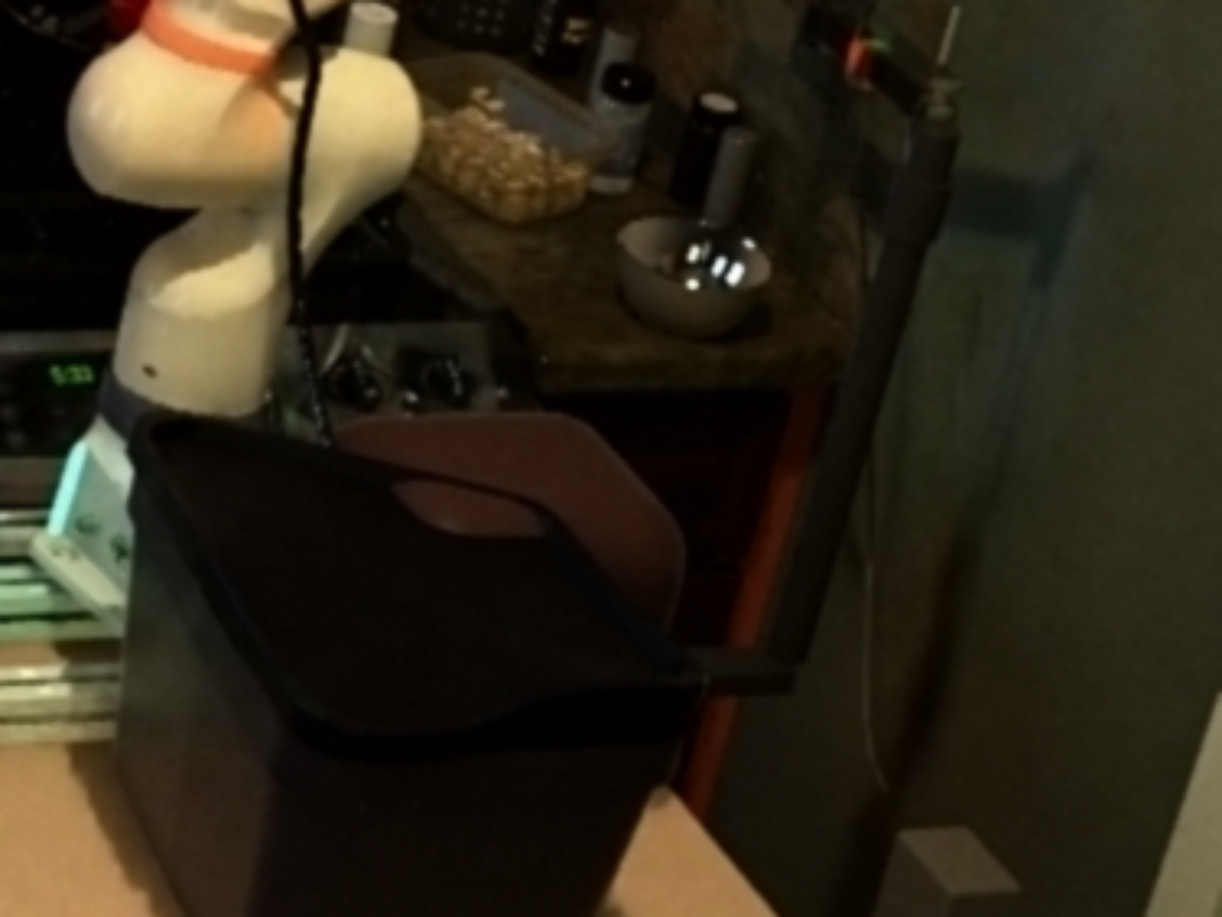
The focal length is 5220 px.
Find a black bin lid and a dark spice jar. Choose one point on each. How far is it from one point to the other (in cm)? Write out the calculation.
Black bin lid: at (398, 677), depth ≈ 323.7 cm
Dark spice jar: at (554, 34), depth ≈ 448.4 cm
Difference across the image ≈ 46.2 cm
Depth difference = 448.4 - 323.7 = 124.7 cm
Straight-line distance = √(difference across the image² + depth difference²) = √(46.2² + 124.7²) = 133.0 cm
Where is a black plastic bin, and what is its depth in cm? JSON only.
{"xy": [385, 873], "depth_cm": 322.4}
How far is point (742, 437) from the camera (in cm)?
416.6
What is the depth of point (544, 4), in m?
4.490
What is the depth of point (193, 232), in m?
3.609
